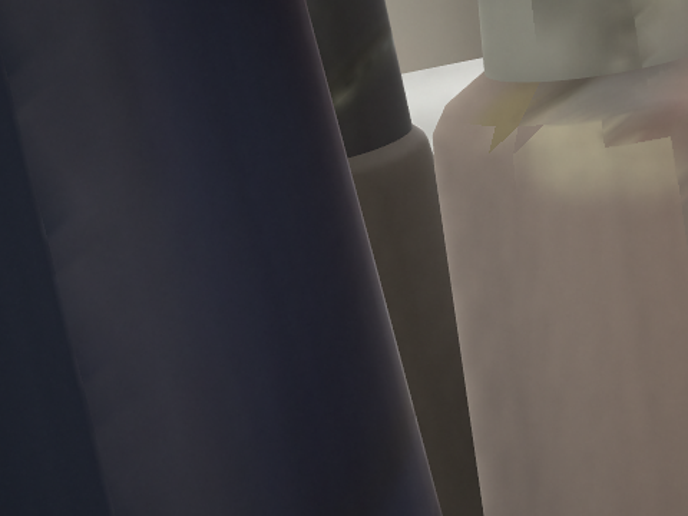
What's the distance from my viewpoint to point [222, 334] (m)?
~0.117 m
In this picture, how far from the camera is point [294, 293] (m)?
~0.121 m
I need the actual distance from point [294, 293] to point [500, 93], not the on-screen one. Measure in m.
~0.050 m
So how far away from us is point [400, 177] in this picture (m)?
~0.235 m
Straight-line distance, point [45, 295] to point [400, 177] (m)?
~0.128 m
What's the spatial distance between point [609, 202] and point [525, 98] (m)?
~0.016 m
